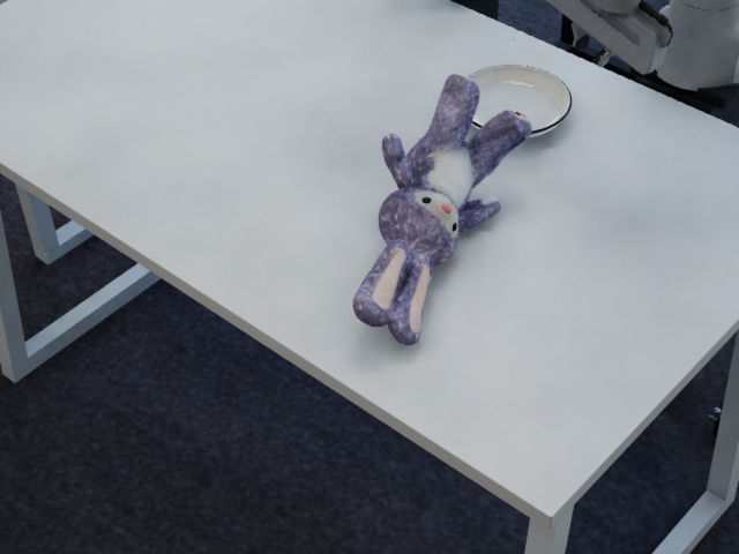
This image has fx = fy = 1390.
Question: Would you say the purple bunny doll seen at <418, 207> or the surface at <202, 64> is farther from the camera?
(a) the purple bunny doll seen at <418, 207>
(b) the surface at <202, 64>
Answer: b

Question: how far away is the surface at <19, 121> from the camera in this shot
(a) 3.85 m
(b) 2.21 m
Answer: b

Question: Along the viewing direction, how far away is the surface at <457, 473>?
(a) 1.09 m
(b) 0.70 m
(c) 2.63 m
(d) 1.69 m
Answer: c

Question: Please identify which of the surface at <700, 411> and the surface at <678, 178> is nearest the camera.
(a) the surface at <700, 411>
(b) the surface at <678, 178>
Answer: b

